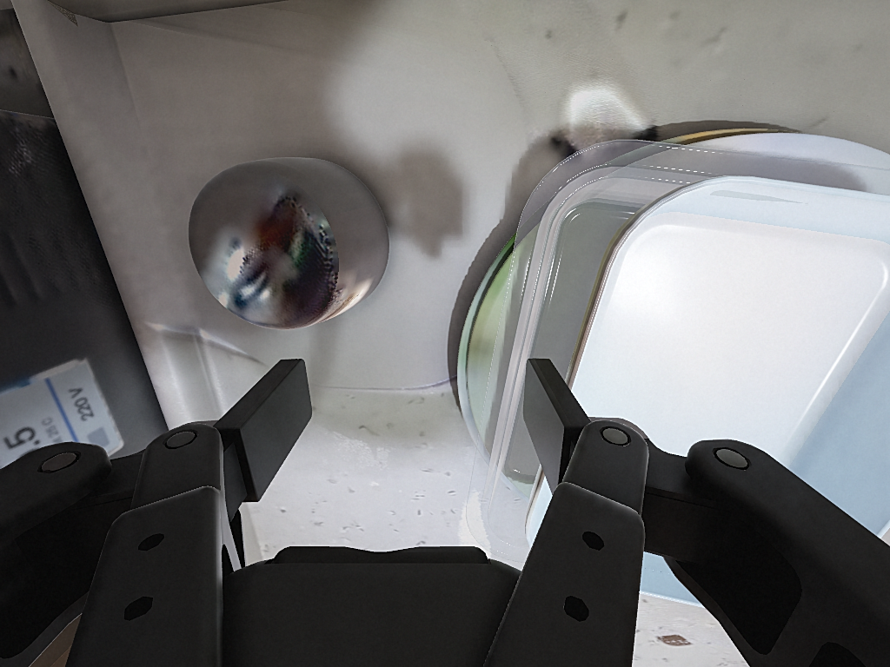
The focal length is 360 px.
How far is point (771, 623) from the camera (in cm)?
6.0
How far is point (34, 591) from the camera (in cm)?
6.4
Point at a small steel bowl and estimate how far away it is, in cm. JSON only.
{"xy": [249, 220], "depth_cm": 16.4}
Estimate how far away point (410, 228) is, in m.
0.216
